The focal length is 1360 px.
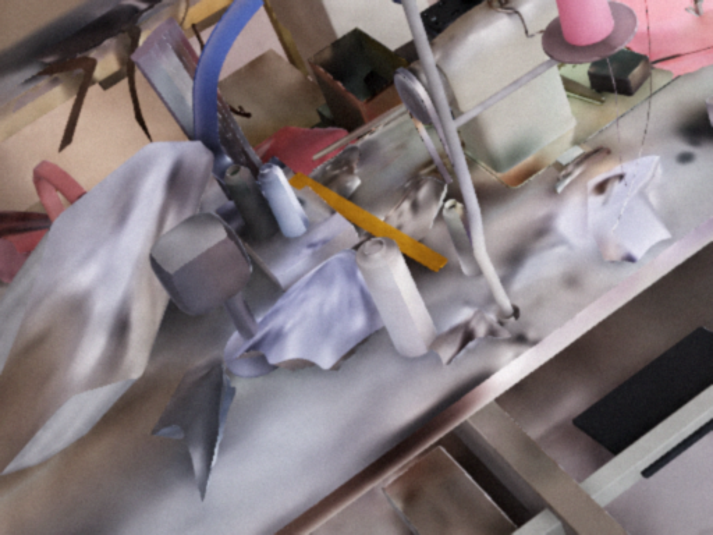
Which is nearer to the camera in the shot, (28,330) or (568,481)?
(28,330)

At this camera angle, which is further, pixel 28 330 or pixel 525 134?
pixel 525 134

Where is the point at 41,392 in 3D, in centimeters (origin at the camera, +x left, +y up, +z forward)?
(38.5, -15.2, 165.6)

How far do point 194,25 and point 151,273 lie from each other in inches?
31.52

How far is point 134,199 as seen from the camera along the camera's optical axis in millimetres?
1777

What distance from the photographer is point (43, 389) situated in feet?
5.444

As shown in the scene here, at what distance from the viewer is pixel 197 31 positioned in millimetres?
2480

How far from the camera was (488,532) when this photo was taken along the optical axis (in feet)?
7.497

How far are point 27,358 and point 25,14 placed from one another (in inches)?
45.36

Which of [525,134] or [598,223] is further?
[525,134]

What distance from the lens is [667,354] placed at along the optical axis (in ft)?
7.970

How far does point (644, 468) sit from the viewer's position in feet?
7.265

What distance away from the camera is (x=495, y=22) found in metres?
1.784

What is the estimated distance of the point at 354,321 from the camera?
1752 mm

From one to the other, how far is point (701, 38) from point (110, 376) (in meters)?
0.963

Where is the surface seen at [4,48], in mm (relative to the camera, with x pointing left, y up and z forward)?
(659, 411, 2544)

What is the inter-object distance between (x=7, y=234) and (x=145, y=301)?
744 millimetres
